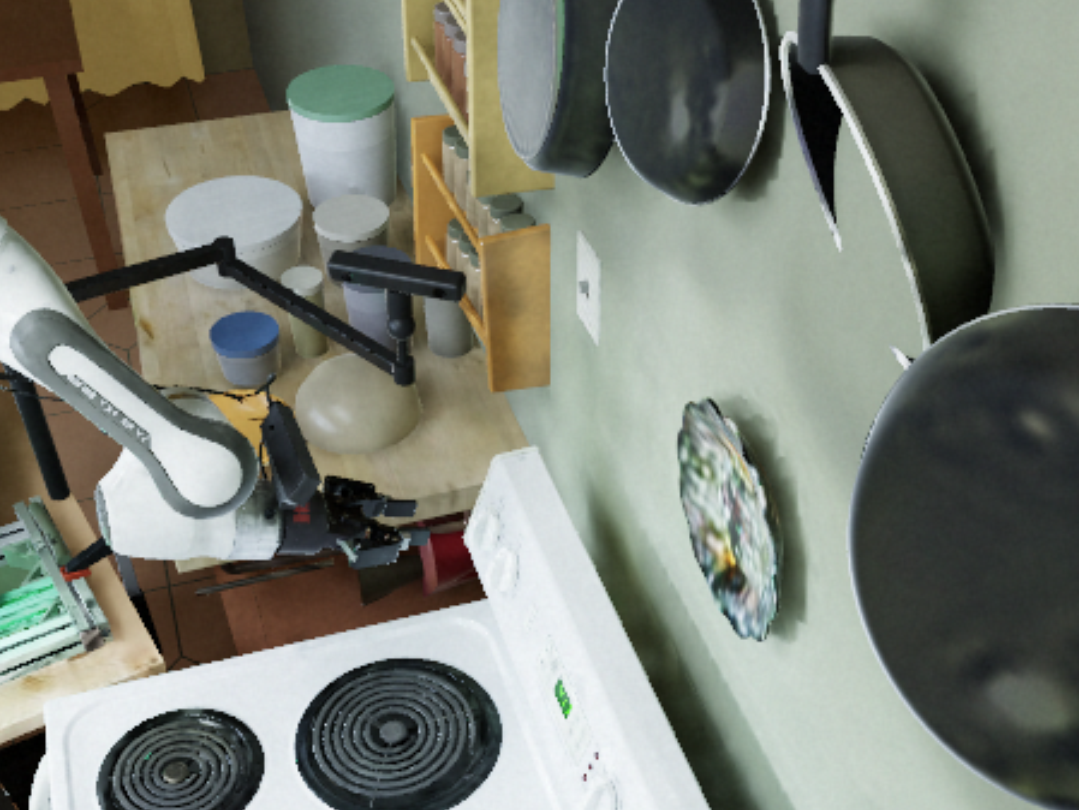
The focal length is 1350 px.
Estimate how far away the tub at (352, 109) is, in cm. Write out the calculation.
Physical size ≈ 16.7 cm
Edge pixels: (296, 138), (393, 134)
Size in pixels = √((393 - 296)² + (138 - 134)²) = 97 px
Depth = focal length × physical size / size in pixels = 1350 × 16.7 / 97 = 232.4 cm
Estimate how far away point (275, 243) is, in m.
2.21
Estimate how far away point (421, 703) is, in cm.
168.6
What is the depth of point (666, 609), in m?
1.52
